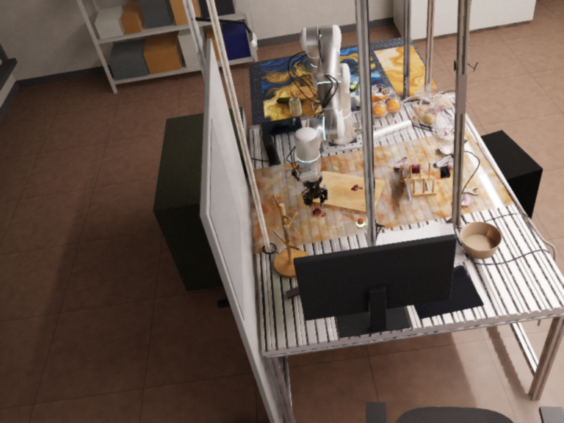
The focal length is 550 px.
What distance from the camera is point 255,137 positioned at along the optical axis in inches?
122.86

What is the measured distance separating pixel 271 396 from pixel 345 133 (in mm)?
1385

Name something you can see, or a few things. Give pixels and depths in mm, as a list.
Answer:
- clear plastic bag (443, 120): 2905 mm
- wooden rack (429, 176): 2641 mm
- brown bowl (482, 242): 2316 mm
- computer monitor (396, 272): 1874 mm
- wooden mug tree stand (286, 268): 2349 mm

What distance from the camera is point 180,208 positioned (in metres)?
2.882

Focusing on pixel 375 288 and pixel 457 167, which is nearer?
pixel 375 288

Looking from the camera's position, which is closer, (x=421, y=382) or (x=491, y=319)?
(x=491, y=319)

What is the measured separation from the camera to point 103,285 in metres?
3.483

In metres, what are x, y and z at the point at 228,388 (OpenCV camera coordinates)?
(-0.279, 0.917, 2.829)

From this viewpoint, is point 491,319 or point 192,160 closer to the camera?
point 491,319

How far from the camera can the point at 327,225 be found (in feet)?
8.284

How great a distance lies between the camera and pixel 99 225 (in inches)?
154.17

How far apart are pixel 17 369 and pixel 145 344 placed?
739mm

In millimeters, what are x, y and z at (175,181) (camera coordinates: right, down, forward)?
(-591, -165, 3027)

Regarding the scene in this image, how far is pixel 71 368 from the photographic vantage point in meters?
3.060

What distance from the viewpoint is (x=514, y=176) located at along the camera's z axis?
121.61 inches

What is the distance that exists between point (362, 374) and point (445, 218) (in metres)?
0.920

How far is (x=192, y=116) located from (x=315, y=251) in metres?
1.510

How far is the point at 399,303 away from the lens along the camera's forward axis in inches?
78.47
